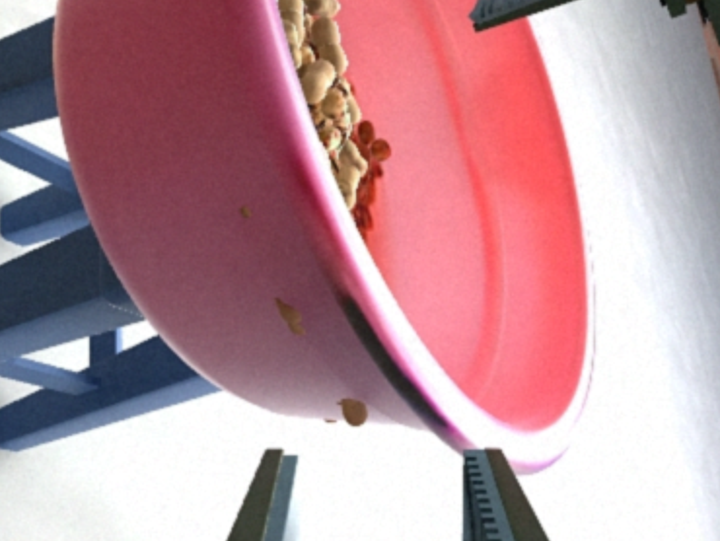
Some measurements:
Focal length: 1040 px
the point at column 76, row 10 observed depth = 46cm
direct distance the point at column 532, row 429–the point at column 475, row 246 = 22cm
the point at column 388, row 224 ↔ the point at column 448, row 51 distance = 13cm
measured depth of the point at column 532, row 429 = 50cm
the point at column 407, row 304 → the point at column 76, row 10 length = 30cm
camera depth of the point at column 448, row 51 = 71cm
